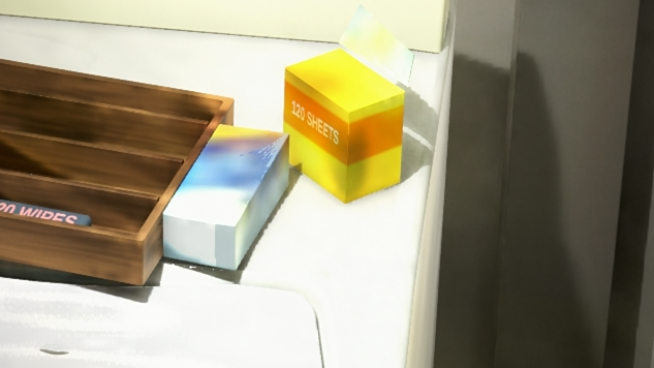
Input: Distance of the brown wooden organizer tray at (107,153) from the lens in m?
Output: 2.97 m
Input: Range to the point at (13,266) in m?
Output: 2.92 m
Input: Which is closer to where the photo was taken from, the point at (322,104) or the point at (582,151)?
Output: the point at (322,104)
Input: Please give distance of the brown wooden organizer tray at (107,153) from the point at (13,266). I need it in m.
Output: 0.15 m
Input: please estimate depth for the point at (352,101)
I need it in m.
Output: 2.95 m
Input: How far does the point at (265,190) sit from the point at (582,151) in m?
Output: 0.91 m
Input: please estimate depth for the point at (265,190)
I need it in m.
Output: 2.94 m
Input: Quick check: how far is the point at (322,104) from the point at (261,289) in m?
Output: 0.20 m
